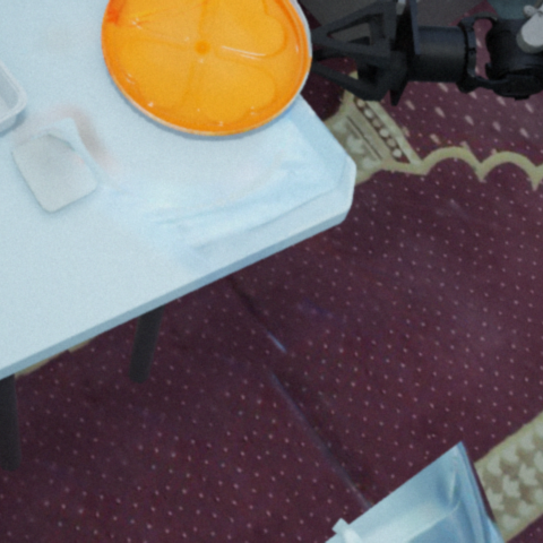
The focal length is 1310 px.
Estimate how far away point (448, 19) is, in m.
2.137
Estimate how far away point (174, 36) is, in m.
1.281
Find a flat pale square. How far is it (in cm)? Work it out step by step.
Pixel: (65, 178)
Endpoints: (28, 186), (79, 155)
Span in pixels = sqrt((79 - 28)^2 + (186 - 155)^2) = 60 px
True span: about 5.7 cm
Depth = focal length * true span / span in pixels = 1310 * 5.7 / 60 = 124.5 cm
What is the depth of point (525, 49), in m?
1.305
